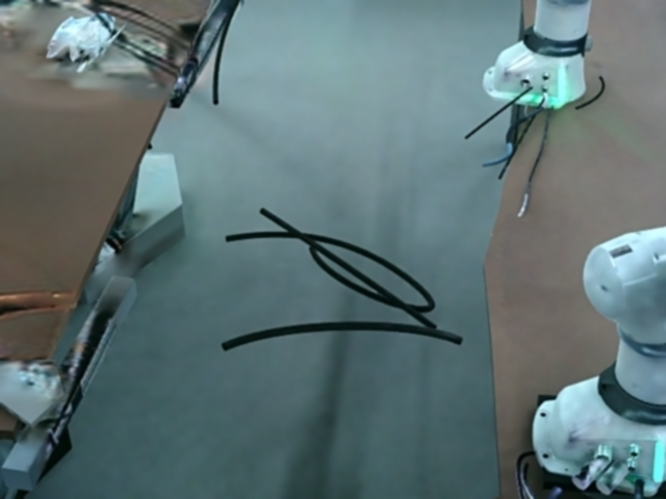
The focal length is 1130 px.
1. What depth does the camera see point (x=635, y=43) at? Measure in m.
Looking through the camera, point (x=635, y=43) is about 2.67 meters away.
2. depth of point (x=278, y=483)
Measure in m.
The range from the camera to point (x=278, y=483) is 2.55 meters.
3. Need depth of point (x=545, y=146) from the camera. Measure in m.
Point (x=545, y=146) lies at roughly 2.32 meters from the camera.
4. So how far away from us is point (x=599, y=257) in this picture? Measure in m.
Point (x=599, y=257) is at a depth of 1.39 meters.
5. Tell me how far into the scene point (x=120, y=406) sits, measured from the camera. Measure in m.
Looking through the camera, point (x=120, y=406) is about 2.75 meters away.
